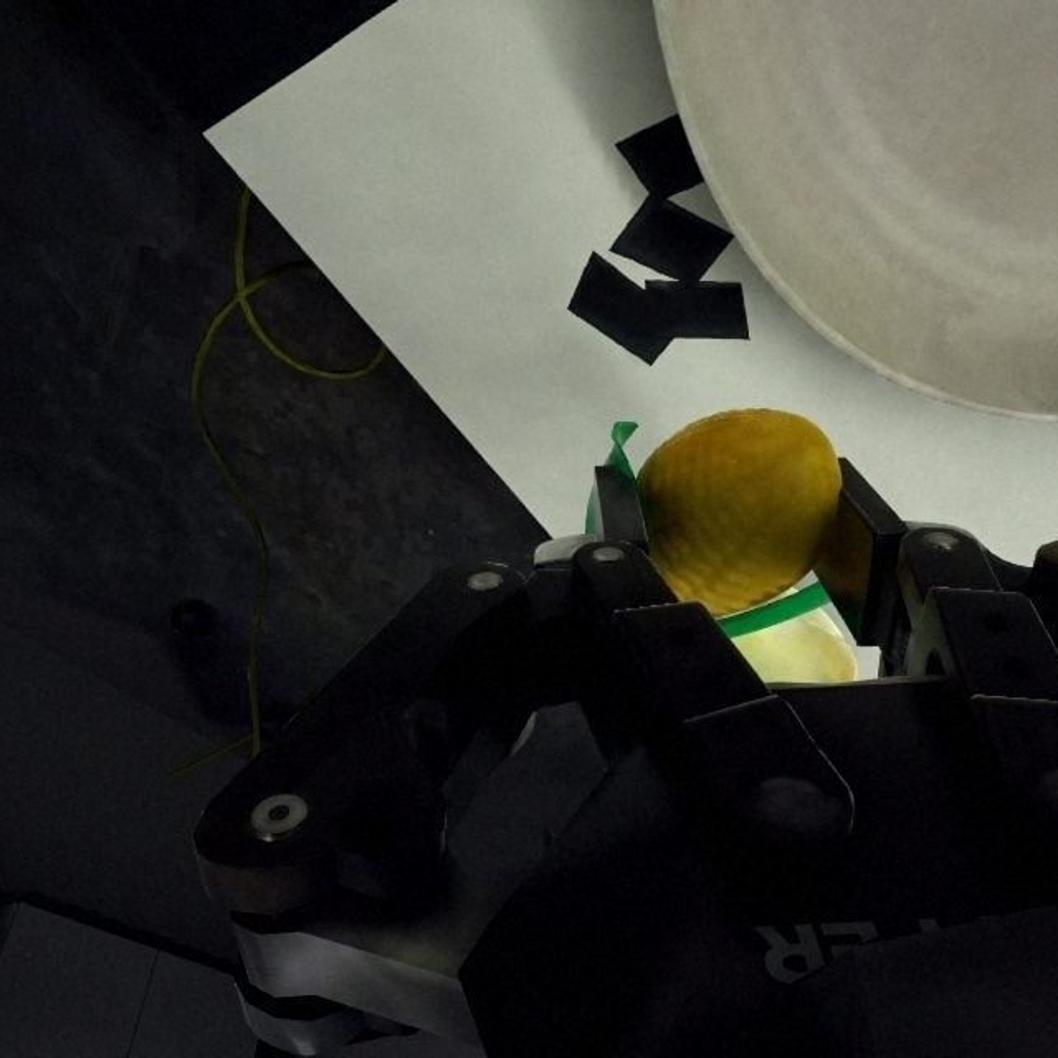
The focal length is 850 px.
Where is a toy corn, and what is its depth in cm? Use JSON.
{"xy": [748, 523], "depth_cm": 14.9}
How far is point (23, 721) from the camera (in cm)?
172.6
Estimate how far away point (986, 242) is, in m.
0.214
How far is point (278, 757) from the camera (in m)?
0.088
